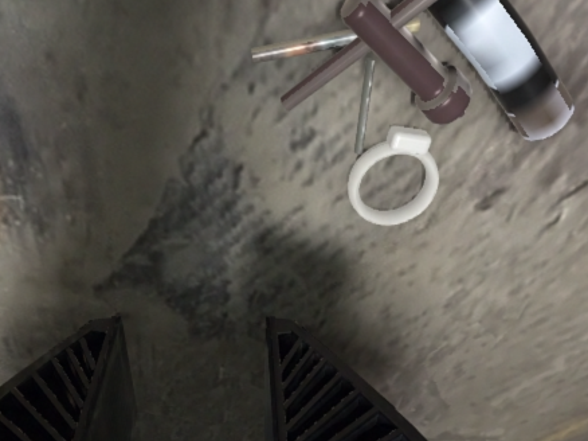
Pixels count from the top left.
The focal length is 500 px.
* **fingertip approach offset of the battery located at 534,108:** 0.038 meters.
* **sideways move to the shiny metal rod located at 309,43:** 0.017 meters to the right.
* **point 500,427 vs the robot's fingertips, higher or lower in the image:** Lower.
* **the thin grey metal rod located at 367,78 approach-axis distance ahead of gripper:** 0.048 meters.
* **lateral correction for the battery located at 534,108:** Right.
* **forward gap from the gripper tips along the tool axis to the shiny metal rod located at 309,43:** 0.047 meters.
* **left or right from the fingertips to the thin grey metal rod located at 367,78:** Right.
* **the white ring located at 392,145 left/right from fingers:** 0.037 meters to the right.
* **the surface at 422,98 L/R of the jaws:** Right.
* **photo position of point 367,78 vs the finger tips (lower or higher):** Higher.
